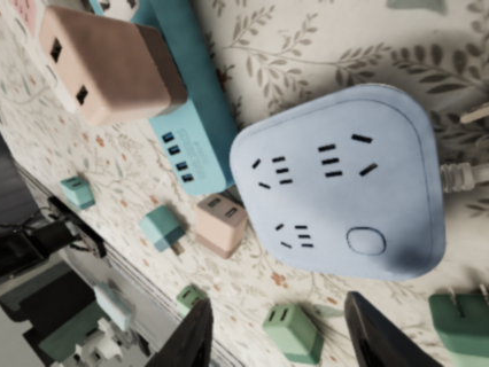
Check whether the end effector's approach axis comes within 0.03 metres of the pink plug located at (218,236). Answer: No.
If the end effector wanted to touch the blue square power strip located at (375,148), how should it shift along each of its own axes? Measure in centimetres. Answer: Right by 3.9 centimetres, up by 7.1 centimetres and forward by 1.6 centimetres.
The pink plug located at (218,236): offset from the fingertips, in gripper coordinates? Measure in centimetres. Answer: Left by 4.2 centimetres, down by 1.7 centimetres and forward by 7.3 centimetres.
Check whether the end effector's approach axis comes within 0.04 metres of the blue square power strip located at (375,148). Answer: No.
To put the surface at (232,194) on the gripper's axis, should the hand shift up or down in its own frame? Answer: Up.
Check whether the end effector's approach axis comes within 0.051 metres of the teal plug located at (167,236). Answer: No.
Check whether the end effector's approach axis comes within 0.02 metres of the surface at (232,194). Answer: No.
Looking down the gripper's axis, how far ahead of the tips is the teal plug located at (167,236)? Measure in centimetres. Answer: 12.0 centimetres.
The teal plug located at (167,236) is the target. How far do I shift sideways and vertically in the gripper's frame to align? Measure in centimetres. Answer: Left by 11.1 centimetres and down by 5.4 centimetres.
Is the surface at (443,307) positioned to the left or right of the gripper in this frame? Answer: Right.
